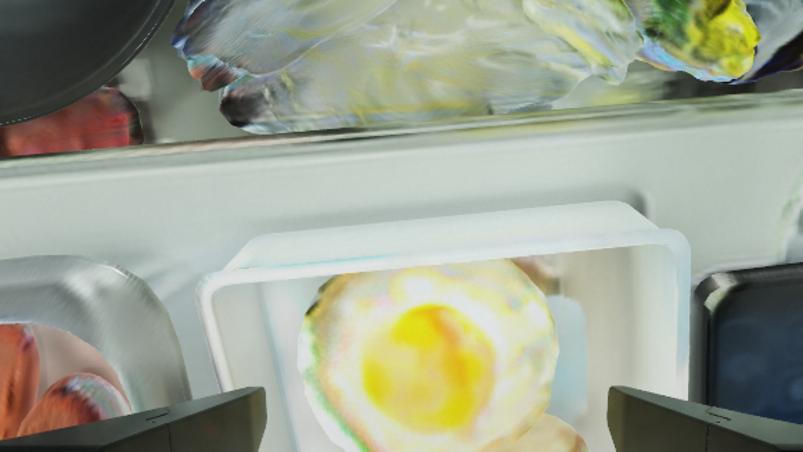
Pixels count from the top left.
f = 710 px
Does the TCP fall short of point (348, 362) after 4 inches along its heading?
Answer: No.
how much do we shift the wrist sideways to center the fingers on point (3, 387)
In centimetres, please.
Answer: 12.7 left
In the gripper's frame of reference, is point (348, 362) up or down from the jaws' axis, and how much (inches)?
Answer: 0.4 down
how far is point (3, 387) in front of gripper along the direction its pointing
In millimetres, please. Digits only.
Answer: 25
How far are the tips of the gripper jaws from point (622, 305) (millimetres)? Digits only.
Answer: 86
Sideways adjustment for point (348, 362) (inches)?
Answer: 1.1 left
